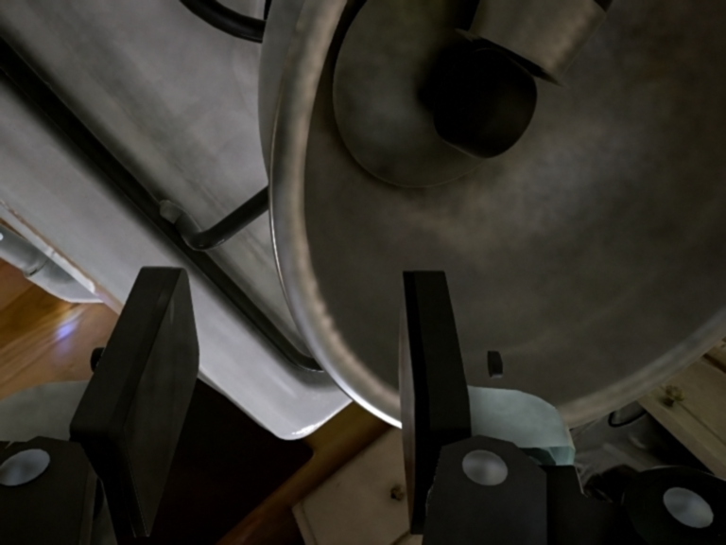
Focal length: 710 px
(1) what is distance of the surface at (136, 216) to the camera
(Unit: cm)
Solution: Approximately 25.2 centimetres.
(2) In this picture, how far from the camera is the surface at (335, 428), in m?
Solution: Approximately 1.721 metres.
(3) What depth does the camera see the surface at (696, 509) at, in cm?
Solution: Approximately 6.9 centimetres.
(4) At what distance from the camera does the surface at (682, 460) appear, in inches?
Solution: Approximately 71.0 inches.
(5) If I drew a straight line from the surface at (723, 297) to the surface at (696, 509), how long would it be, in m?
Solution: Approximately 0.170 metres.
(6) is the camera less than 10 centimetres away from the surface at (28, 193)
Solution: No.
